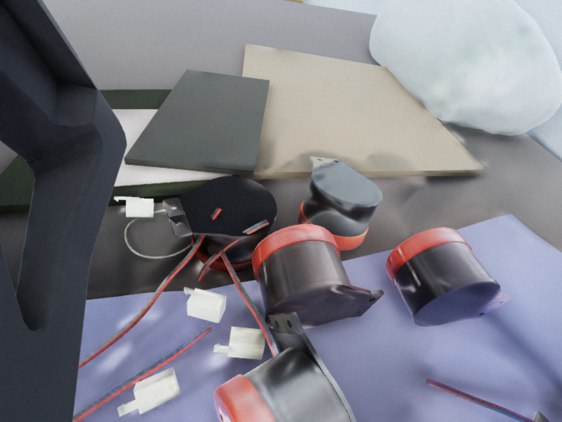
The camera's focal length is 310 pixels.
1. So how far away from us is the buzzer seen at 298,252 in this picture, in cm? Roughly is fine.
The buzzer seen at 298,252 sits about 16 cm away.
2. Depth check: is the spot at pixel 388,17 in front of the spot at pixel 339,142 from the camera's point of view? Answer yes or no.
No
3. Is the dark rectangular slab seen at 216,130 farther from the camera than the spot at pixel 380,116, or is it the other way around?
The spot at pixel 380,116 is further away.
